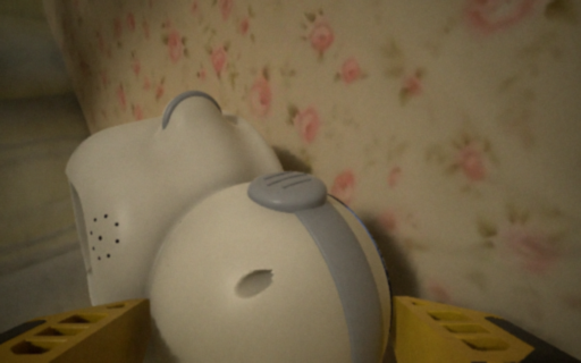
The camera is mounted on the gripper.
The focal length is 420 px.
Query: How far off is the surface at [396, 332] from whoever took this picture? [cm] Number only.
Result: 14.9
Query: Identify the one closer to the camera: the surface at [308, 66] or the surface at [400, 48].
Result: surface at [400, 48]
Query: Depth estimate for the surface at [555, 83], please. [cm] Number only.
Result: 14.2
Query: Please tell me the depth of the surface at [194, 213] as seen from the camera. [cm] Number only.
Result: 14.8
